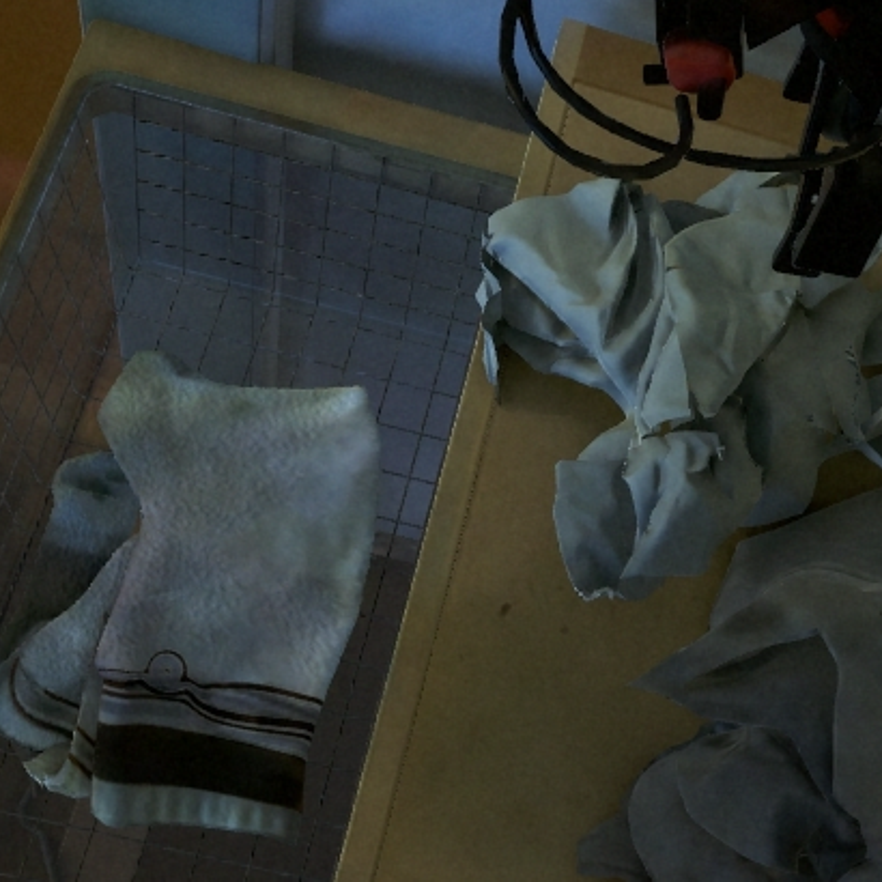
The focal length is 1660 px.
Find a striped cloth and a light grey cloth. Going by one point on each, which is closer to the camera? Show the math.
Striped cloth: pixel (151, 728), depth ≈ 100.0 cm
Light grey cloth: pixel (571, 319), depth ≈ 78.4 cm
Comparison: 78.4 < 100.0
Closer to the camera: light grey cloth
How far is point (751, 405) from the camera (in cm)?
79.4
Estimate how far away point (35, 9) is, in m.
2.118
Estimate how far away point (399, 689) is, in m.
0.782
